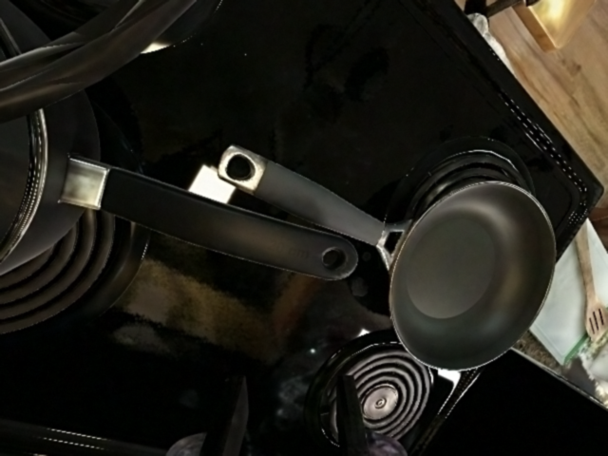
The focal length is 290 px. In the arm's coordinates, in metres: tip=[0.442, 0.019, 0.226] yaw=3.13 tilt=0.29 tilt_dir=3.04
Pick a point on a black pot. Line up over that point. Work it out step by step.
Black pot: at (58, 208)
Spot straight below the gripper: (247, 259)
Gap right in the image ≈ -0.115 m
Gap up in the image ≈ 0.071 m
Image right, in the arm's axes = (cos(yaw), sin(yaw)) = (cos(3.13), sin(3.13)) = (-1.000, 0.012)
Image up, in the arm's axes = (-sin(yaw), cos(yaw)) = (-0.012, -1.000)
Move = gap right × image right + gap up × image up = -0.115 × (-1.000, 0.012) + 0.071 × (-0.012, -1.000) = (0.114, -0.072) m
Goal = tip + move = (0.442, 0.019) + (0.114, -0.072) = (0.556, -0.053) m
Distance to move = √(0.114² + (-0.072)²) = 0.135 m
Lined up before the move (within 0.02 m)? 0.135 ≥ 0.02, so no
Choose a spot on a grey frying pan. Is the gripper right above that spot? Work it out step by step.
Grey frying pan: at (468, 256)
Spot straight below the gripper: (247, 259)
Gap right in the image ≈ 0.258 m
Gap up in the image ≈ -0.015 m
Image right, in the arm's axes = (cos(yaw), sin(yaw)) = (cos(3.13), sin(3.13)) = (-1.000, 0.012)
Image up, in the arm's axes = (-sin(yaw), cos(yaw)) = (-0.012, -1.000)
Move = gap right × image right + gap up × image up = 0.258 × (-1.000, 0.012) + (-0.015) × (-0.012, -1.000) = (-0.258, 0.018) m
Goal = tip + move = (0.442, 0.019) + (-0.258, 0.018) = (0.184, 0.037) m
Distance to move = √((-0.258)² + 0.018²) = 0.259 m
Lined up (within 0.02 m)? 0.259 ≥ 0.02, so no
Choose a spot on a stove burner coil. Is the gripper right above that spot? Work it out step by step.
Stove burner coil: at (378, 397)
Spot straight below the gripper: (247, 259)
Gap right in the image ≈ 0.152 m
Gap up in the image ≈ -0.194 m
Image right, in the arm's axes = (cos(yaw), sin(yaw)) = (cos(3.13), sin(3.13)) = (-1.000, 0.012)
Image up, in the arm's axes = (-sin(yaw), cos(yaw)) = (-0.012, -1.000)
Move = gap right × image right + gap up × image up = 0.152 × (-1.000, 0.012) + (-0.194) × (-0.012, -1.000) = (-0.150, 0.196) m
Goal = tip + move = (0.442, 0.019) + (-0.150, 0.196) = (0.292, 0.215) m
Distance to move = √((-0.150)² + 0.196²) = 0.247 m
Lined up (within 0.02 m)? 0.247 ≥ 0.02, so no
